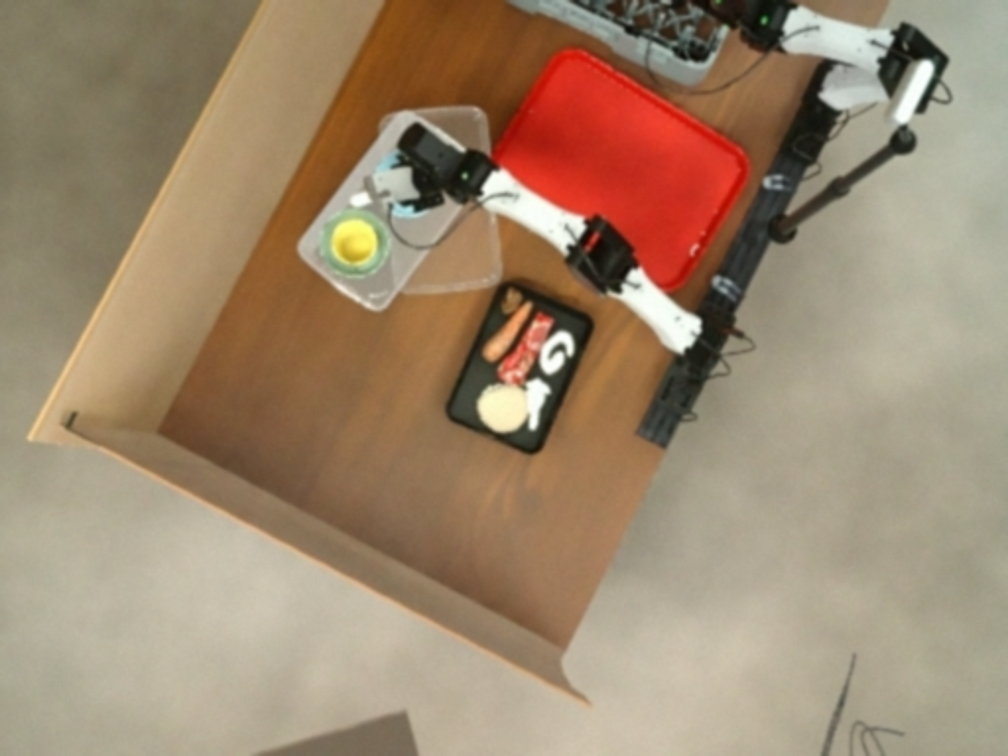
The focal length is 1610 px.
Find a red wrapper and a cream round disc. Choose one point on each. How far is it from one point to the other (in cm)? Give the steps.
Red wrapper: at (538, 335), depth ≈ 281.9 cm
Cream round disc: at (508, 410), depth ≈ 282.6 cm
Difference across the image ≈ 14.1 cm
Depth difference = 282.6 - 281.9 = 0.7 cm
Distance = sqrt(difference across the image^2 + depth difference^2) = sqrt(14.1^2 + 0.7^2) = 14.1 cm
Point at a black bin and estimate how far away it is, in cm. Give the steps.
Location: (475, 369)
Edges: (489, 438), (550, 297)
Apparent span = sqrt((550 - 489)^2 + (438 - 297)^2) = 154 px
Real span ≈ 27.1 cm
Depth = focal length * real span / apparent span = 1610 * 27.1 / 154 = 283.3 cm
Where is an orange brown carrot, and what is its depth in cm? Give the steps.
Location: (495, 343)
Edges: (486, 358), (529, 311)
Apparent span = sqrt((529 - 486)^2 + (358 - 311)^2) = 64 px
Real span ≈ 11.4 cm
Depth = focal length * real span / apparent span = 1610 * 11.4 / 64 = 286.8 cm
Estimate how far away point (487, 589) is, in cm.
280.9
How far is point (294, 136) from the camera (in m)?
2.67
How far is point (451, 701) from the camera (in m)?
3.55
